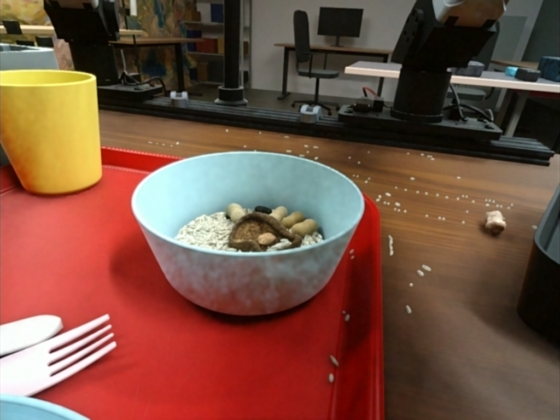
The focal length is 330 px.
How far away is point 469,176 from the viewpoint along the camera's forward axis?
0.360 m

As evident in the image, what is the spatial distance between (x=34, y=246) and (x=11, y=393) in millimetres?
108

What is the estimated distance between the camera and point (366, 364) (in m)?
0.128

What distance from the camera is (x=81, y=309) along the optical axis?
0.161 m

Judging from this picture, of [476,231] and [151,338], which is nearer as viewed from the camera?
[151,338]

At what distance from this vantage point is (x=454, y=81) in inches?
61.22

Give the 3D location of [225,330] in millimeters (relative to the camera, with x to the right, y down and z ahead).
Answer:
(-26, 56, 154)

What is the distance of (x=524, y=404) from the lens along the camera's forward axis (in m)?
0.135

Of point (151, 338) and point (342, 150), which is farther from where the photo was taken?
point (342, 150)

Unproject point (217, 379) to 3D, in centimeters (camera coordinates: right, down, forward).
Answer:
(-2.5, 6.8, 13.3)

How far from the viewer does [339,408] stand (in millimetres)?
123

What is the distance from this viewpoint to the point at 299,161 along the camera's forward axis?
0.222 m

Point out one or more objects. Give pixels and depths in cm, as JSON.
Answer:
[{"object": "white utensil", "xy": [26, 372], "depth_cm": 12.8}, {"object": "white spoon", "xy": [29, 331], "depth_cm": 14.1}, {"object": "peanut shell", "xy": [313, 225], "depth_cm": 20.8}, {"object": "food crumb", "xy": [497, 226], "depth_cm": 24.7}, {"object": "yellow cup", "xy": [64, 156], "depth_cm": 24.4}]

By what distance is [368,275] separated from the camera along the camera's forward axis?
174mm

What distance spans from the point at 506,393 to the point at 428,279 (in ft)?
0.238

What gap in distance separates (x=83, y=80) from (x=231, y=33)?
0.277 metres

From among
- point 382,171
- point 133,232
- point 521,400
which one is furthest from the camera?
point 382,171

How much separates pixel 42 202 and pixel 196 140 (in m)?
0.202
